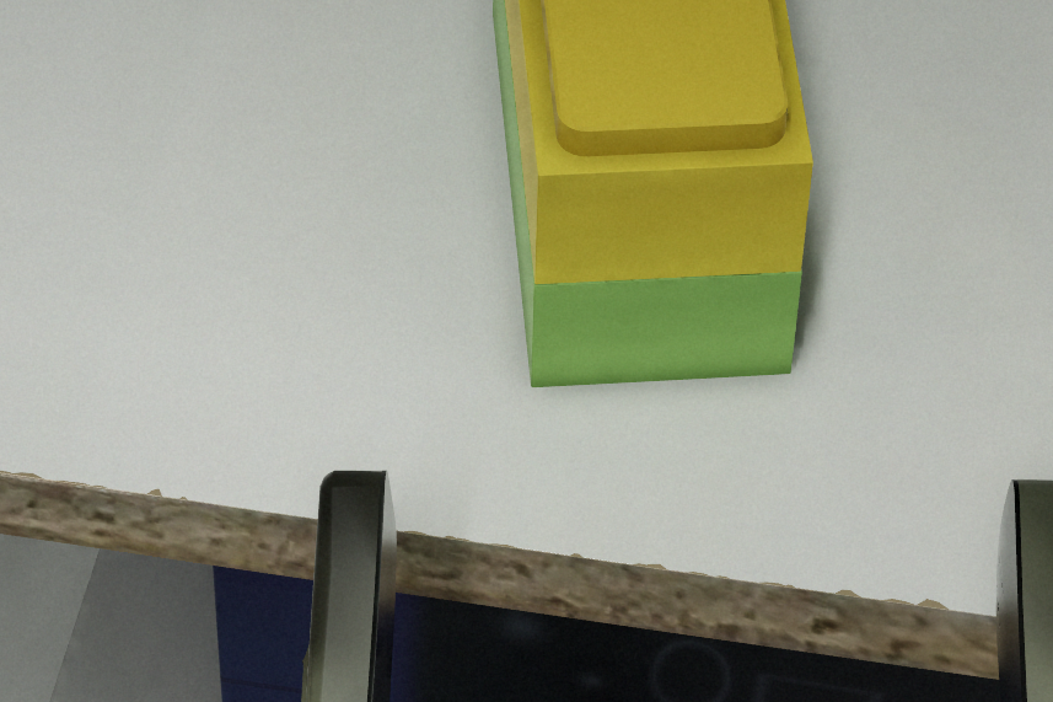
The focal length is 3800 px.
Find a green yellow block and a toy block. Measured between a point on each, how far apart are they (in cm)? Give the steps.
Green yellow block: pixel (644, 344), depth ≈ 45.9 cm
Toy block: pixel (678, 107), depth ≈ 43.5 cm
Gap across the image ≈ 2.7 cm
Depth gap = 45.9 - 43.5 = 2.4 cm
Distance = √(gap across the image² + depth gap²) = √(2.7² + 2.4²) = 3.6 cm
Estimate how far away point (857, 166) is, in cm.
48.7
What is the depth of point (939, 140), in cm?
49.0
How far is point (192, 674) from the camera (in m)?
0.712
